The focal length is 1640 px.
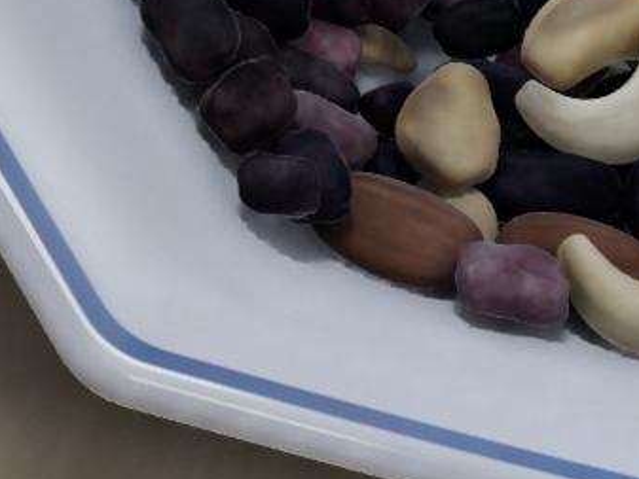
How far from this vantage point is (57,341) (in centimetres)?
13.7

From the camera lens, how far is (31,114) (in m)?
0.147

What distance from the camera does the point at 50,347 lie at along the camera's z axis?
187 millimetres

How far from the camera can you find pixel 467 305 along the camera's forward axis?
17.2cm

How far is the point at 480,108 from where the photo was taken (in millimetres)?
187

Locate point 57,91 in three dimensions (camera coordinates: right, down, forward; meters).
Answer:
(-0.024, -0.013, 0.152)

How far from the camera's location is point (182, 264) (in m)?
0.148

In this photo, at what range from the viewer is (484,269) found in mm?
170

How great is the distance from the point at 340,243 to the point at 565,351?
0.027 meters

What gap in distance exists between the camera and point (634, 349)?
17.5 centimetres

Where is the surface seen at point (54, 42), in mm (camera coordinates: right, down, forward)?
(-25, -19, 160)

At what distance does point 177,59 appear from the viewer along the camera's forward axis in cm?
17.9

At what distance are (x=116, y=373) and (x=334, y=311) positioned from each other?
0.031 meters

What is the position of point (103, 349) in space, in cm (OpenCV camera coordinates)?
(-1.8, 0.9, 13.5)
